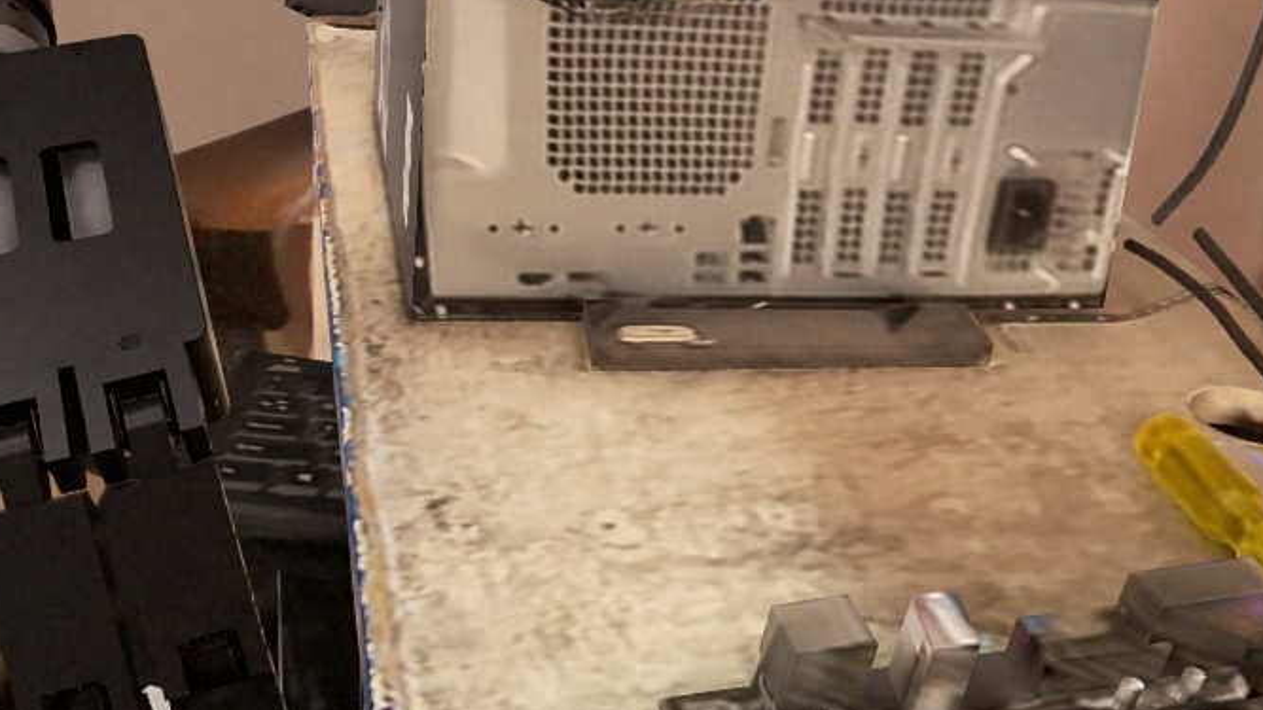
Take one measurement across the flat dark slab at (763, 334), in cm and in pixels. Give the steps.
Real size ≈ 17.5 cm
Opposite edges: (585, 334), (987, 334)
Size in pixels = 987 - 585 = 402 px
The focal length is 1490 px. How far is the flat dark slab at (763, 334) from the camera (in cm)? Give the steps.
Distance from the camera = focal length * real size / size in pixels = 1490 * 17.5 / 402 = 64.9 cm
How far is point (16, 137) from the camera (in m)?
0.441
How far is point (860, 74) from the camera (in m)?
0.598
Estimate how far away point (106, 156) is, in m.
0.438
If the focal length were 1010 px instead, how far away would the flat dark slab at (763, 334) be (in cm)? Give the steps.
Distance from the camera = focal length * real size / size in pixels = 1010 * 17.5 / 402 = 44.0 cm
